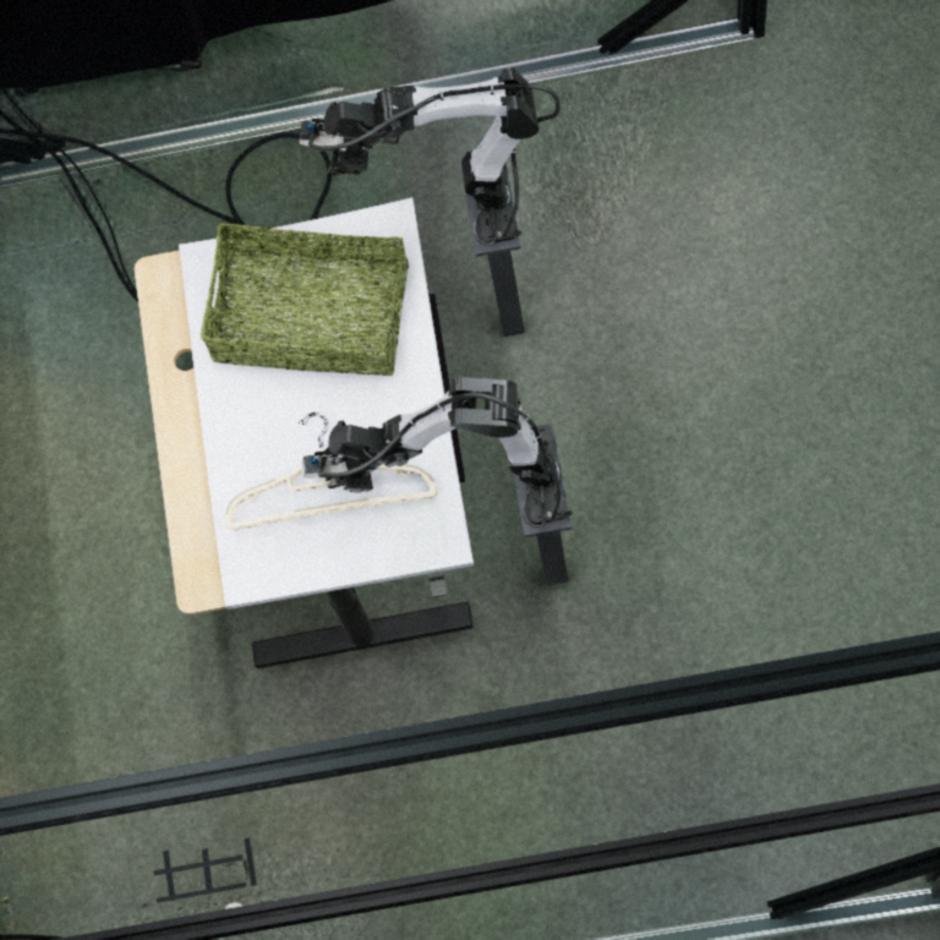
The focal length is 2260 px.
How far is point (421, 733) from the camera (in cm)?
287.3
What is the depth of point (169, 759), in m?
5.049
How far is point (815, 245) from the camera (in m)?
5.352
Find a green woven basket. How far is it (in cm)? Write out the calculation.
Pixel: (258, 355)
Edge pixels: (208, 292), (402, 308)
Size in pixels = sqrt((402 - 208)**2 + (308 - 292)**2) = 195 px
True size ~ 39.6 cm
Distance = focal length * true size / size in pixels = 2260 * 39.6 / 195 = 459.0 cm
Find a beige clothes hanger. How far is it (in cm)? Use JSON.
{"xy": [431, 481], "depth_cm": 450.2}
